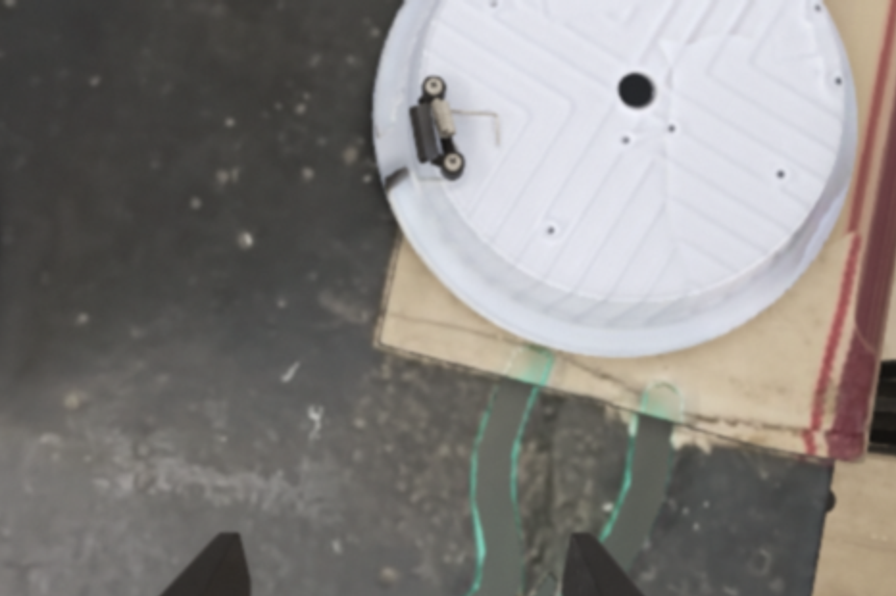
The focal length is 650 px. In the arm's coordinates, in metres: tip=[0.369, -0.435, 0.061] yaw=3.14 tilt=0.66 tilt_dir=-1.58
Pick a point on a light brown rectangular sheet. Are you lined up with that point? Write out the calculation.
Light brown rectangular sheet: at (796, 391)
Going straight down, the gripper lands at: (415, 462)
Gap right in the image ≈ 0.137 m
Gap up in the image ≈ 0.025 m
Image right, in the arm's axes = (cos(yaw), sin(yaw)) = (cos(3.14), sin(3.14)) = (-1.000, 0.002)
Image up, in the arm's axes = (-sin(yaw), cos(yaw)) = (-0.002, -1.000)
Move = gap right · image right + gap up · image up = 0.137 · (-1.000, 0.002) + 0.025 · (-0.002, -1.000) = (-0.137, -0.025) m
Goal = tip + move = (0.369, -0.435) + (-0.137, -0.025) = (0.232, -0.460) m
Length of the move = √((-0.137)² + (-0.025)²) = 0.139 m
Lined up (within 0.02 m)? 0.139 ≥ 0.02, so no
